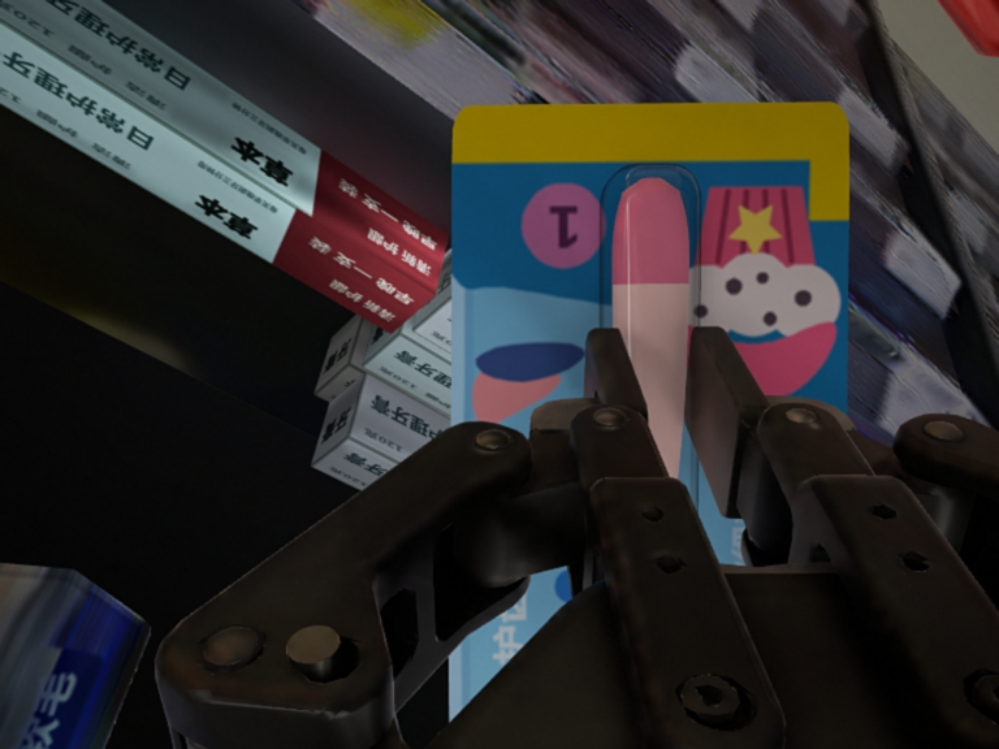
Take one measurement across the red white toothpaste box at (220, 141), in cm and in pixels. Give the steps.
Physical size: about 6.0 cm
Edge pixels: (181, 210), (246, 98)
Size in the image = sqrt((246 - 181)^2 + (210 - 98)^2) = 129 px
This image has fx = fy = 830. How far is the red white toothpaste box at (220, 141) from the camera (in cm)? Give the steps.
Depth = focal length * physical size / size in the image = 830 * 6.0 / 129 = 38.6 cm
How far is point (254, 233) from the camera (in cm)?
39.3
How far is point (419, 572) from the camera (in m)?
0.10
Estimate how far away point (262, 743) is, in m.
0.08
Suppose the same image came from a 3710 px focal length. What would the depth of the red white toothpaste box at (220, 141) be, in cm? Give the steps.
Depth = focal length * physical size / size in the image = 3710 * 6.0 / 129 = 172.6 cm
